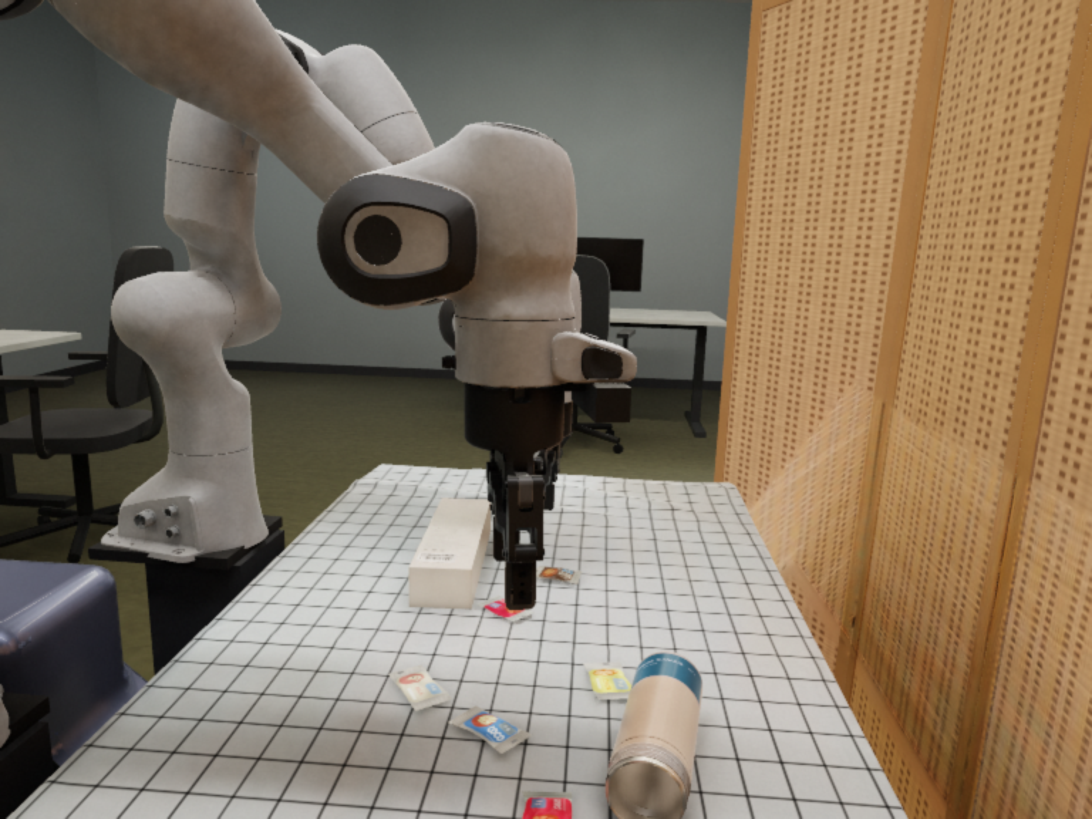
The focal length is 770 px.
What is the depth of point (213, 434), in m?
1.055
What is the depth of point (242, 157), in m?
0.989
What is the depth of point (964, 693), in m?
1.095
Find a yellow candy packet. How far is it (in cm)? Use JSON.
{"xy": [603, 677], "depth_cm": 80.0}
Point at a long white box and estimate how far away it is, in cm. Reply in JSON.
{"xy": [444, 559], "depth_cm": 96.9}
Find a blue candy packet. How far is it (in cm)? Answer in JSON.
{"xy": [479, 717], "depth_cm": 72.8}
